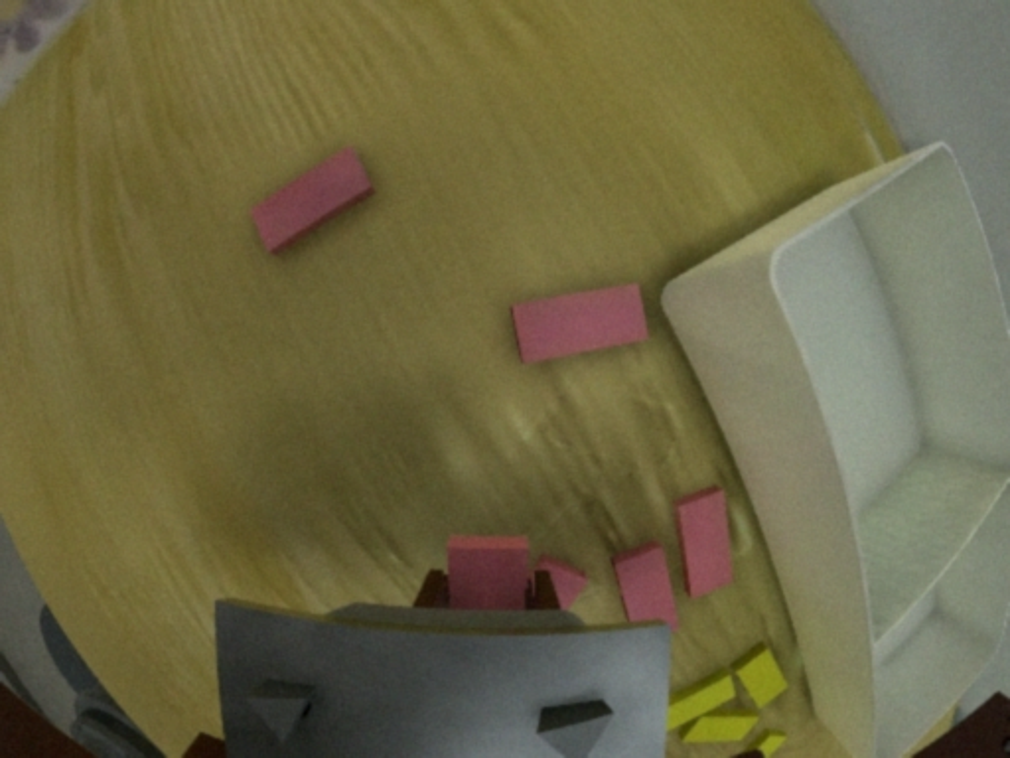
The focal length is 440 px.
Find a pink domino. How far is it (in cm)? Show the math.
Position in the image: (588, 330)
Opposite edges: (514, 335), (642, 310)
Size in pixels = sqrt((642 - 514)**2 + (335 - 310)**2) = 130 px
Physical size ~ 4.5 cm
Distance = focal length * physical size / size in pixels = 440 * 4.5 / 130 = 15.2 cm
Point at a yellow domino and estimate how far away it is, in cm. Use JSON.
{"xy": [681, 703], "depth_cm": 16.2}
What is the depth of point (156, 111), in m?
0.14
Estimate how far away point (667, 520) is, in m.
0.16
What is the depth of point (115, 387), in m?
0.15
